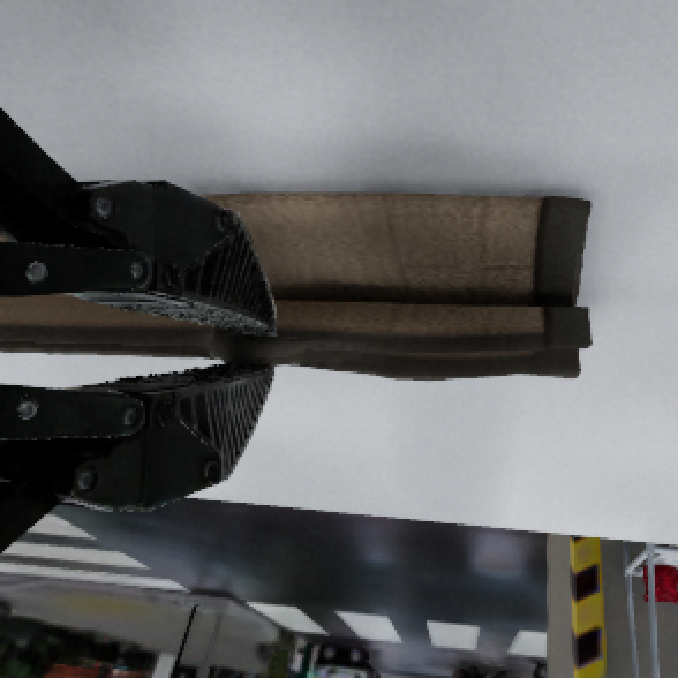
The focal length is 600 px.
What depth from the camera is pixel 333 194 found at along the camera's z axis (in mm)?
218

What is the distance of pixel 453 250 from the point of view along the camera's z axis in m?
0.227

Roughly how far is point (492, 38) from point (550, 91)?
0.078 feet

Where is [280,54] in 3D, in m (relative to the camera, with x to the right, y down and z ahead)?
(-0.015, -0.085, 0.182)

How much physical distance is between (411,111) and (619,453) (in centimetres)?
27.2

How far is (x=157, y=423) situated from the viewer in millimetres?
140

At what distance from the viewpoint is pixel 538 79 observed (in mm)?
166

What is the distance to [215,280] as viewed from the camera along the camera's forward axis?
0.159m

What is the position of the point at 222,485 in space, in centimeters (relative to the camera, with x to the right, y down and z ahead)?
(-9.2, 12.4, 54.7)

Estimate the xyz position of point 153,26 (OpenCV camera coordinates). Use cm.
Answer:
(-5.2, -9.2, 18.5)

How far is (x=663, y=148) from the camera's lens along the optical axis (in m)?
0.173

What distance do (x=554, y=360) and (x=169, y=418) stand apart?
0.406ft

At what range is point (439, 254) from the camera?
0.232m

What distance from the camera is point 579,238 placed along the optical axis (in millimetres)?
203

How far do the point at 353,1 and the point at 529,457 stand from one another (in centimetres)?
30.9

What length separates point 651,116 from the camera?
0.165 metres
